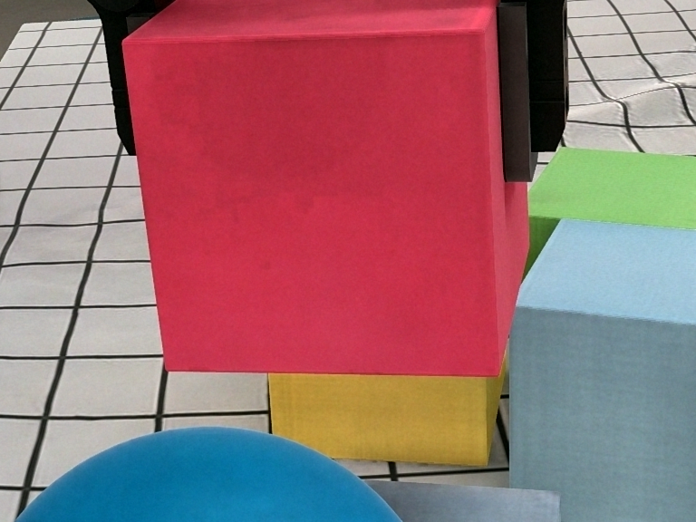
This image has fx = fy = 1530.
Input: Depth of the surface at (613, 445) minus depth of the pink cube near (261, 254) (cm)? Digits only.
Output: 13.7
Input: For this image, determine the depth of the surface at (167, 33). Report lengths in cm. Digits only.
Output: 29.5
Input: What distance separates the surface at (457, 198) from the camera (cm)? Digits only.
Output: 29.1
Input: Which is the more faraway one, the surface at (150, 146) or the surface at (646, 376)?
Output: surface at (646, 376)
Input: Between the pink cube near (261, 254) and the surface at (167, 33), what's the distance (cm)? Digits only.
Output: 4.7
